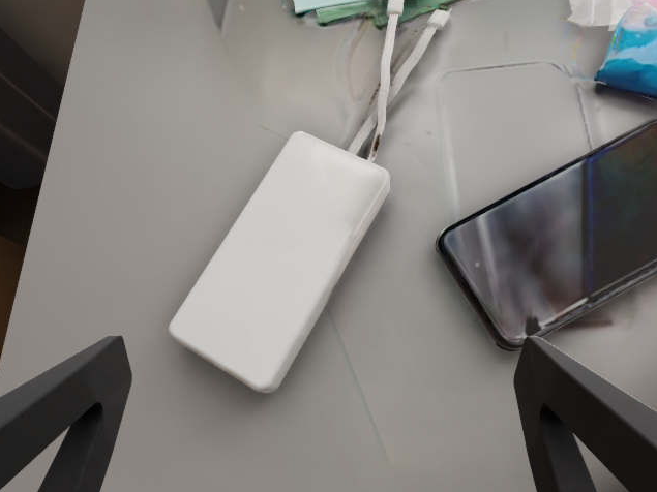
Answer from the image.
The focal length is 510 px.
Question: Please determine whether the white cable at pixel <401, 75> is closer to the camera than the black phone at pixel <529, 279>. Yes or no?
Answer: no

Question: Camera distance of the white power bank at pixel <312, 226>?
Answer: 0.290m

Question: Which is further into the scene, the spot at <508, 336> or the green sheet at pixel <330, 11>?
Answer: the green sheet at pixel <330, 11>

